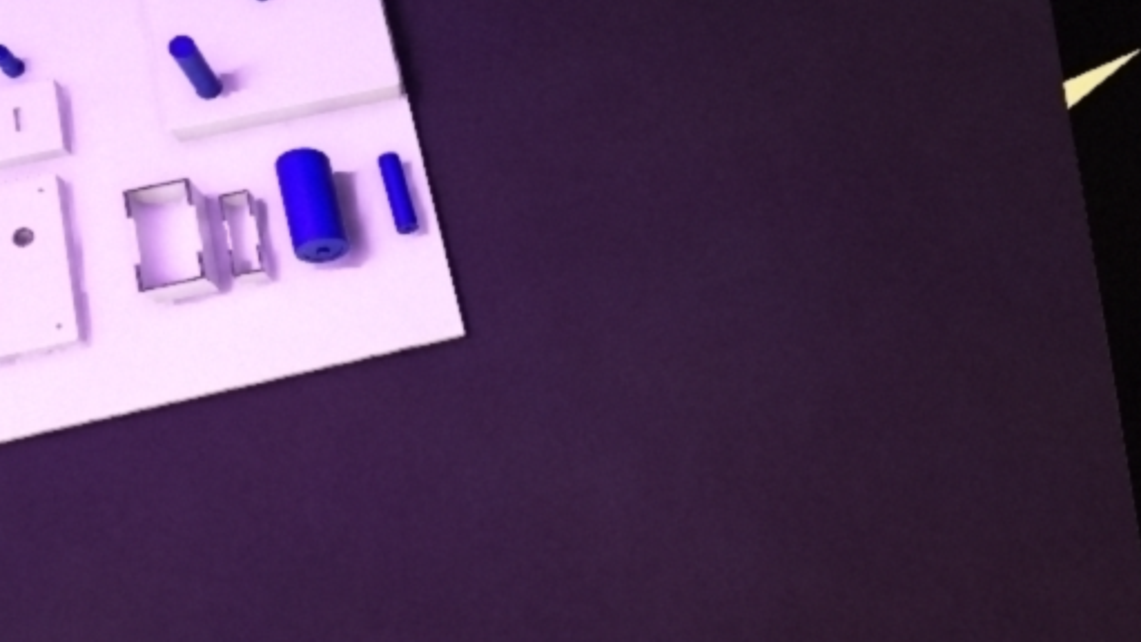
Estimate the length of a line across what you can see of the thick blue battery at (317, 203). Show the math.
Real span ≈ 3.2 cm
Edge pixels: (285, 211), (338, 199)
Apparent span = √((338 - 285)² + (211 - 199)²) = 54 px
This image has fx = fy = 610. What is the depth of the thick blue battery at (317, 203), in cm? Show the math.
Distance from the camera = focal length · real span / apparent span = 610 · 3.2 / 54 = 36.1 cm
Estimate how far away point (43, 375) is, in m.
0.37
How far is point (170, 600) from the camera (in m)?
0.35
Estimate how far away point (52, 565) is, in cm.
35.6
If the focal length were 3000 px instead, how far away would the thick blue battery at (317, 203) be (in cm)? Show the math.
Distance from the camera = focal length · real span / apparent span = 3000 · 3.2 / 54 = 177.8 cm
